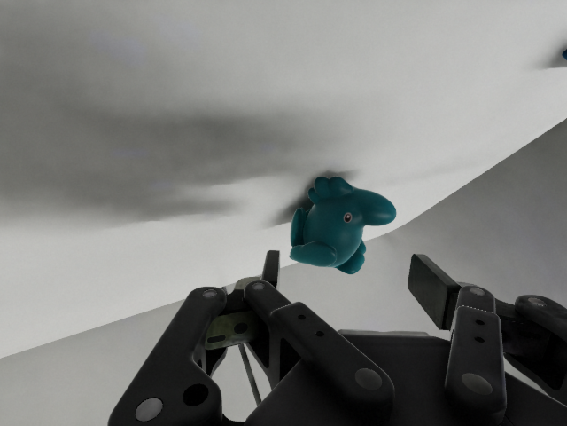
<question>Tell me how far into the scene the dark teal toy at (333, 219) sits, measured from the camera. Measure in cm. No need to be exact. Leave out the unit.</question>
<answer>18</answer>
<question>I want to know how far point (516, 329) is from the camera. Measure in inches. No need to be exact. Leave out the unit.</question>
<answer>4</answer>
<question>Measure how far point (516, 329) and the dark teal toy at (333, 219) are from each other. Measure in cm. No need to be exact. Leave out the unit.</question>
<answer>10</answer>
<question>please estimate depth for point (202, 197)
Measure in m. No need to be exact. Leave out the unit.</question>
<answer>0.15</answer>
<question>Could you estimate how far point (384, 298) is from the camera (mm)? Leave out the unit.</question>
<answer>445</answer>
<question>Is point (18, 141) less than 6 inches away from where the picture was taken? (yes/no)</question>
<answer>Yes.</answer>
